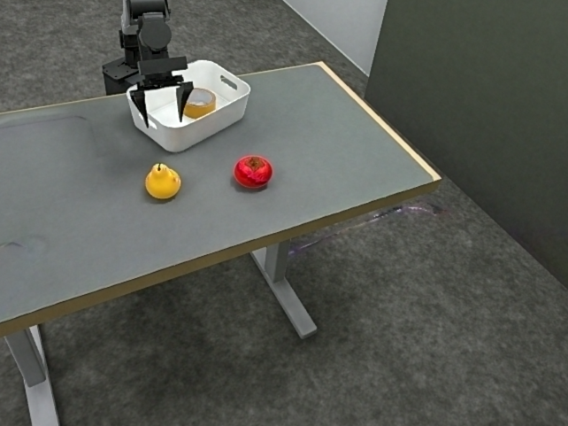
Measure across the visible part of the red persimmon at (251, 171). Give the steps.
True span ≈ 9.0 cm
Edge pixels: (233, 171), (272, 171)
Span in the image = 272 - 233 = 39 px
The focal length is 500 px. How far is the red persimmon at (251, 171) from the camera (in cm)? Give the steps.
Depth = focal length × true span / span in the image = 500 × 9.0 / 39 = 115.4 cm
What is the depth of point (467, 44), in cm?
222.0
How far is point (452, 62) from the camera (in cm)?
231.9
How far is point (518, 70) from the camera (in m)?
2.033
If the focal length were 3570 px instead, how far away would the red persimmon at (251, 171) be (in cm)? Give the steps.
Depth = focal length × true span / span in the image = 3570 × 9.0 / 39 = 823.8 cm
